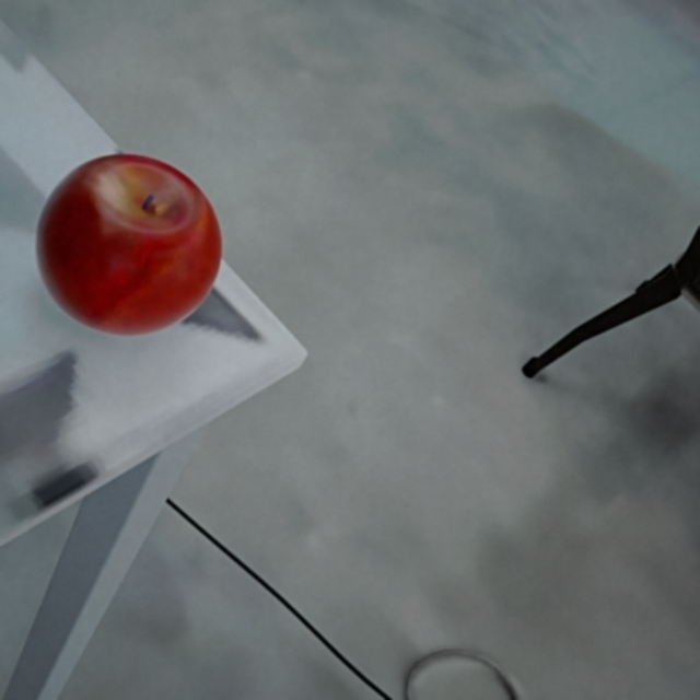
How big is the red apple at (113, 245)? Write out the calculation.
Real size ≈ 8.1 cm
Opposite edges: (35, 245), (222, 245)
Size in the image = 222 - 35 = 187 px
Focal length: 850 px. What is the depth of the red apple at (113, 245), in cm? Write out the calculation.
Depth = focal length × real size / size in the image = 850 × 8.1 / 187 = 36.8 cm
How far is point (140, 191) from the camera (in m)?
0.381
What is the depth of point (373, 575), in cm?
130.6
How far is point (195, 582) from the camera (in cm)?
117.9
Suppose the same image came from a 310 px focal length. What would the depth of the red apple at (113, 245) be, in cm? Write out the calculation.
Depth = focal length × real size / size in the image = 310 × 8.1 / 187 = 13.4 cm
